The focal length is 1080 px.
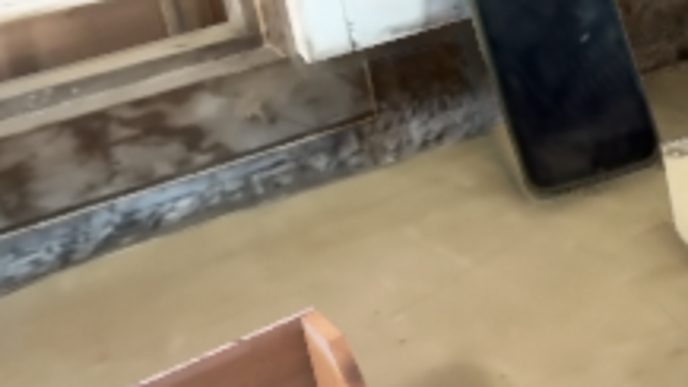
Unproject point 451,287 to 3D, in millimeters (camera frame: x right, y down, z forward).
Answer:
(50, 43, 498)

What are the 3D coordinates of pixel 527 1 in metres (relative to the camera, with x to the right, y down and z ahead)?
(0.095, -0.100, 0.552)

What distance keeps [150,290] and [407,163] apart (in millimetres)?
159

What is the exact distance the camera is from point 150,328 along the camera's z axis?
0.519m

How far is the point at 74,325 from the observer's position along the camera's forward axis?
0.534 m

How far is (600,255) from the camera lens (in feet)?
1.619

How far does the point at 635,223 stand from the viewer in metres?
0.513

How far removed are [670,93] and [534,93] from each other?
0.142 meters

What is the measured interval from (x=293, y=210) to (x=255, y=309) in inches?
3.54

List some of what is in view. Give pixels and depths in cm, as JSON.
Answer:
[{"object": "black phone", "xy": [531, 14], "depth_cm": 55.1}]

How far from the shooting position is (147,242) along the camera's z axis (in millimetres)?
594

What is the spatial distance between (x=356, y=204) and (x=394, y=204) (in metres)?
0.021

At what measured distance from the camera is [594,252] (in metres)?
0.497

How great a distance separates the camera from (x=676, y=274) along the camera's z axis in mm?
464

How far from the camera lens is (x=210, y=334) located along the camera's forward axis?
50.5cm
